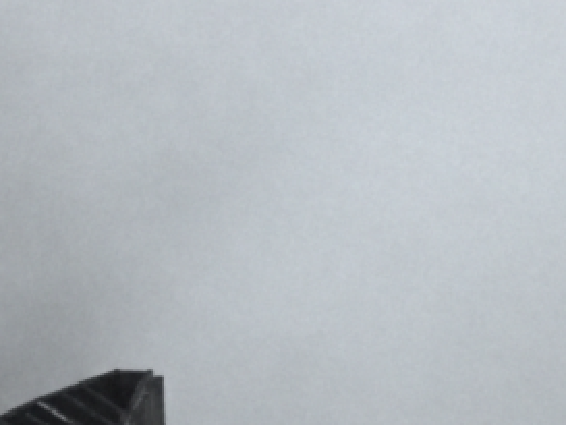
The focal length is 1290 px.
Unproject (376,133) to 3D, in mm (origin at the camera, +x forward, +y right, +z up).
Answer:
(517, 37, 32)

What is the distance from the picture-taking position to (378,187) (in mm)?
514

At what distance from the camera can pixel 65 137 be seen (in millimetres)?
555

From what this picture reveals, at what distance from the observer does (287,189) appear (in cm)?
52.5

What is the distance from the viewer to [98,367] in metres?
0.540

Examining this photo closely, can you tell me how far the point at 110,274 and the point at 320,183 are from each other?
9.7 cm

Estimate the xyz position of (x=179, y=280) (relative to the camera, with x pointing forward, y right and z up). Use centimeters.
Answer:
(53.4, -4.2, -2.8)

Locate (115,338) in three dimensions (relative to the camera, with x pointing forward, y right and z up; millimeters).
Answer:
(539, -69, -52)

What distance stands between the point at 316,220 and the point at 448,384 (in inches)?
3.31

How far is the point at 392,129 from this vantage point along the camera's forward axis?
0.515 meters

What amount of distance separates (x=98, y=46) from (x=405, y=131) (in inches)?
5.48

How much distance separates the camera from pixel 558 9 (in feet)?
1.645

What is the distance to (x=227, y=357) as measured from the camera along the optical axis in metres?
0.525

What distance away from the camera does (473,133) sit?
50.6cm

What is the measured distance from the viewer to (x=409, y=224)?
50.9 cm

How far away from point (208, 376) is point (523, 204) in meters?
0.144
